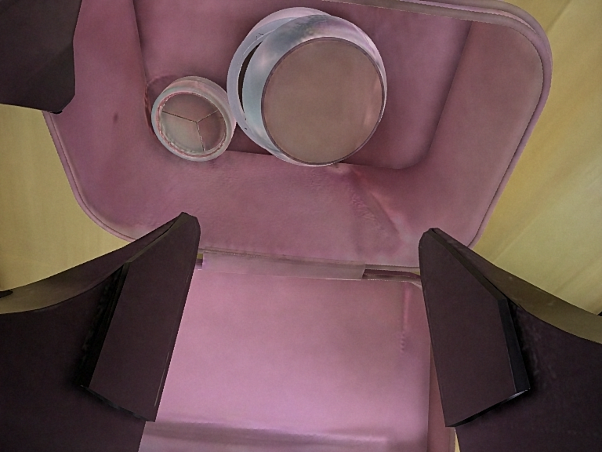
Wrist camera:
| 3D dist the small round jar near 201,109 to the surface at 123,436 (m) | 0.179 |
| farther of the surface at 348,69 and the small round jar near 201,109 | small round jar near 201,109 |
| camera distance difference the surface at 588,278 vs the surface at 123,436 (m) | 0.229 |
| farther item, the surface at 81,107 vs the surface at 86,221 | surface at 86,221 |
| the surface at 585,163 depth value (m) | 0.267 |
